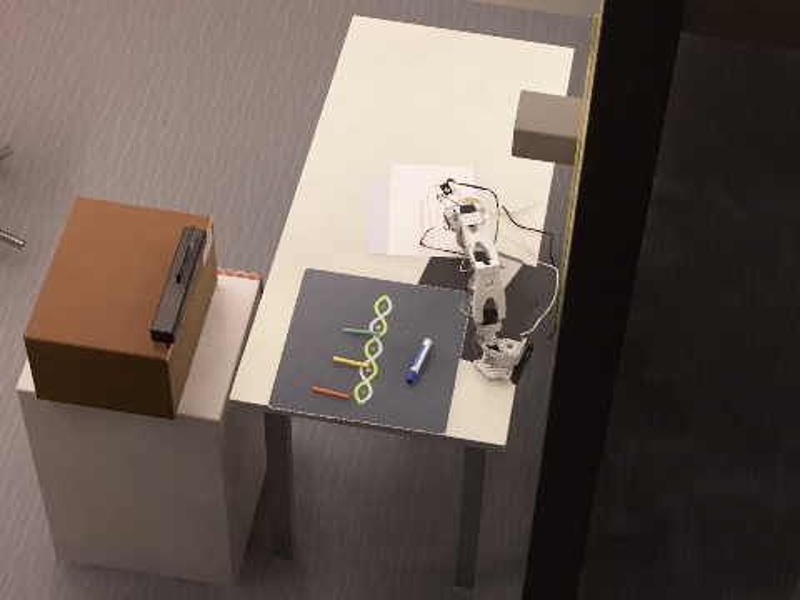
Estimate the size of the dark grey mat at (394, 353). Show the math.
True size ≈ 38.8 cm
Endpoints: (285, 337), (459, 364)
Apparent size = sqrt((459 - 285)^2 + (364 - 337)^2) = 176 px
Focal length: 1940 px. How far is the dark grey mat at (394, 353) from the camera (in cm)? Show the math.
Depth = focal length * true size / apparent size = 1940 * 38.8 / 176 = 427.7 cm
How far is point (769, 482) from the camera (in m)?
4.99
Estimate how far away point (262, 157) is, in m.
5.55
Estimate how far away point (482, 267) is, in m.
4.10
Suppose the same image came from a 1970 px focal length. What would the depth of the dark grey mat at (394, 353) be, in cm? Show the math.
Depth = focal length * true size / apparent size = 1970 * 38.8 / 176 = 434.3 cm
